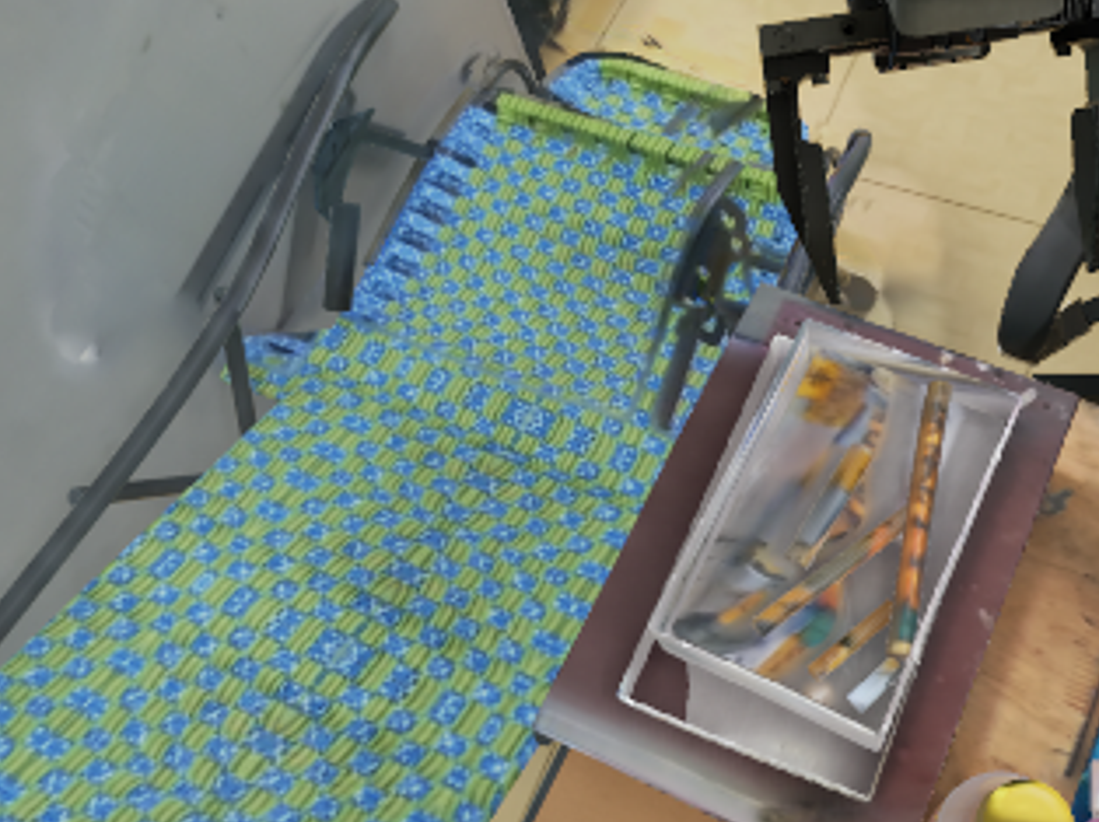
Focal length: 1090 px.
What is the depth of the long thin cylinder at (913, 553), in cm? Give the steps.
True size ≈ 12.9 cm
Endpoints: (898, 660), (938, 381)
Size in the image = √((938 − 898)² + (660 − 381)²) = 282 px
Distance = focal length × true size ÷ size in the image = 1090 × 12.9 ÷ 282 = 49.9 cm
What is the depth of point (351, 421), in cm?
115.8
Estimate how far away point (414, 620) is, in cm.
100.3
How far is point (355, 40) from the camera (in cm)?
118.8
